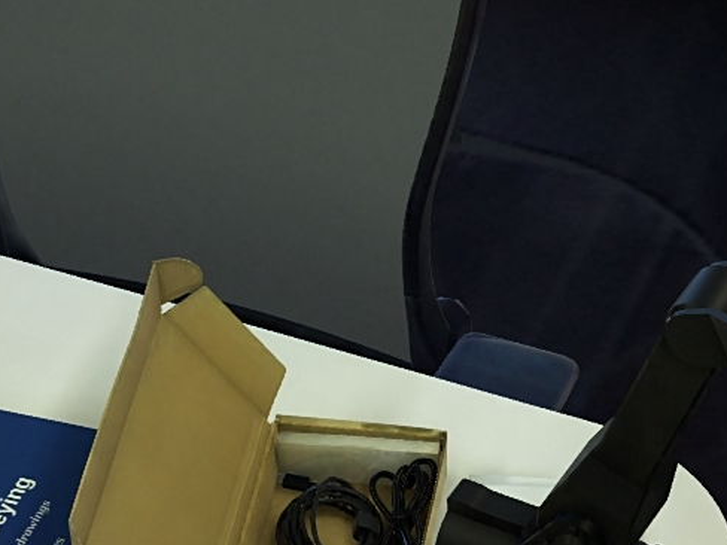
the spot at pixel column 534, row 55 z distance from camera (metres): 4.08
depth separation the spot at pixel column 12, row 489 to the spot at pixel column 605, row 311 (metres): 1.31
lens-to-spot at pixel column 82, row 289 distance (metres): 2.66
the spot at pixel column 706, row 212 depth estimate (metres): 3.86
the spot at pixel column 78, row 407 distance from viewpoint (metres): 2.56
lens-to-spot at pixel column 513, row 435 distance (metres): 2.52
